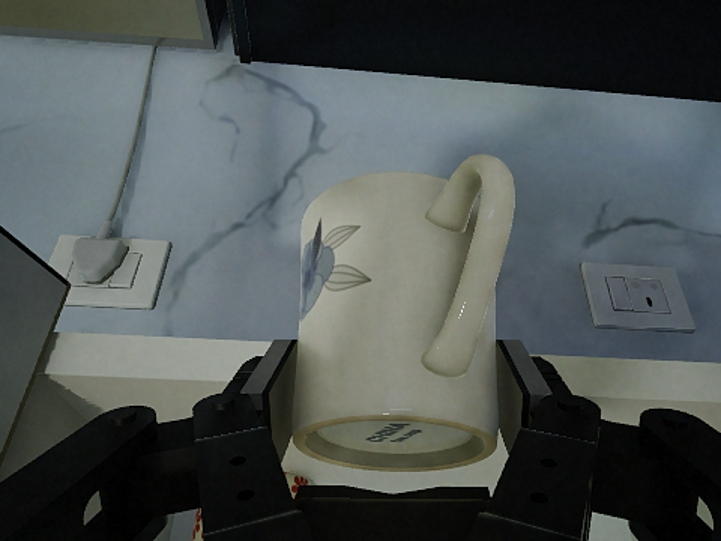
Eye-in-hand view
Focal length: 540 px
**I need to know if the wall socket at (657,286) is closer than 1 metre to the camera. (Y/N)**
Y

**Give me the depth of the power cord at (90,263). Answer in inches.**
Roughly 22.8 inches.

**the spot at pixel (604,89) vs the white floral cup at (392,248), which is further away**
It would be the spot at pixel (604,89).

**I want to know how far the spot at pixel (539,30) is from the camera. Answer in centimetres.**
76.6 centimetres.

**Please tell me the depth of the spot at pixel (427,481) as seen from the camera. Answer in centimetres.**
Maybe 41.7 centimetres.

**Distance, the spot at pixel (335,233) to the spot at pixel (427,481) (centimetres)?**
Somewhere around 32.7 centimetres.

